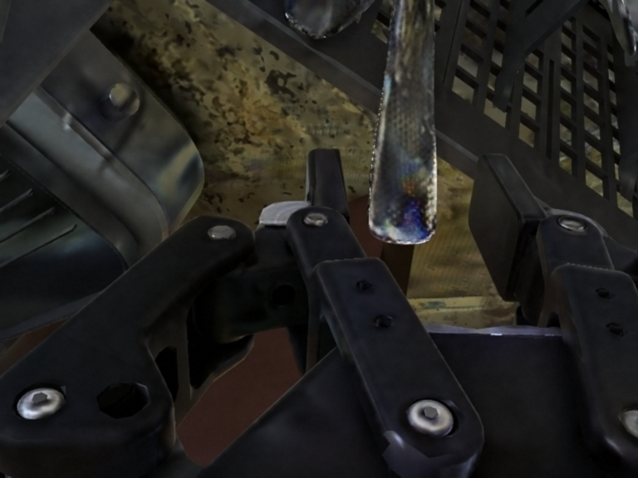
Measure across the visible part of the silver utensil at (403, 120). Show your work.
Actual size ≈ 1.6 cm
Edge pixels: (376, 120), (434, 122)
Size in pixels = √((434 − 376)² + (122 − 120)²) = 58 px
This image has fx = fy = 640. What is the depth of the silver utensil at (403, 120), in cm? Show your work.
Depth = focal length × actual size / size in pixels = 640 × 1.6 / 58 = 17.7 cm
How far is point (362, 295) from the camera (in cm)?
9.5
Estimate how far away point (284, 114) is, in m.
0.367
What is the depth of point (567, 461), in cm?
7.8
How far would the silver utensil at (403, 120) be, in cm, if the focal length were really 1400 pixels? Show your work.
Depth = focal length × actual size / size in pixels = 1400 × 1.6 / 58 = 38.6 cm
